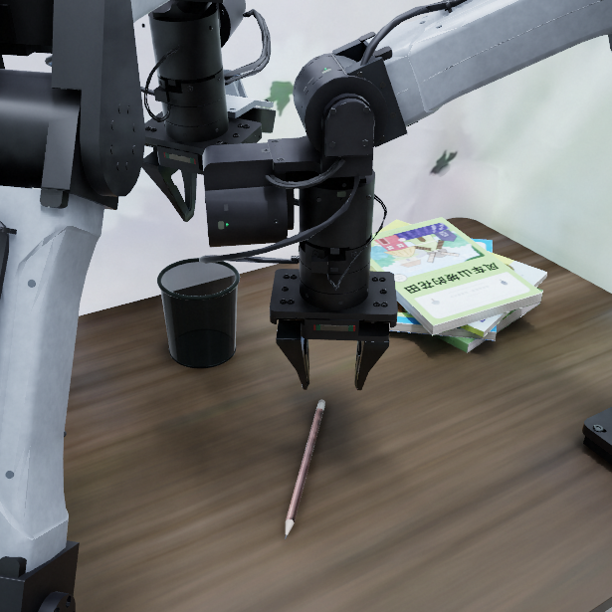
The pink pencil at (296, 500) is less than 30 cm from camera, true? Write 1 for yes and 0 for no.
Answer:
0
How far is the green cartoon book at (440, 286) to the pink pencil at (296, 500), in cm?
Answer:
The distance of the green cartoon book at (440, 286) from the pink pencil at (296, 500) is about 35.3 cm.
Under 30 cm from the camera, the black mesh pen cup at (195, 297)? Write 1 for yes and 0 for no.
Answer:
0
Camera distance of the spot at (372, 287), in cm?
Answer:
The camera is separated from the spot at (372, 287) by 59.8 cm.
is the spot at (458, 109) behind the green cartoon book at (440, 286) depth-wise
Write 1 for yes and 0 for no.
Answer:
1
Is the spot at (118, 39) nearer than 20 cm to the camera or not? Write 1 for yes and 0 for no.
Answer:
0
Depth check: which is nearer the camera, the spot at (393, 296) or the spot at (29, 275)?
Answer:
When the spot at (393, 296) and the spot at (29, 275) are compared by distance to the camera, the closer is the spot at (29, 275).
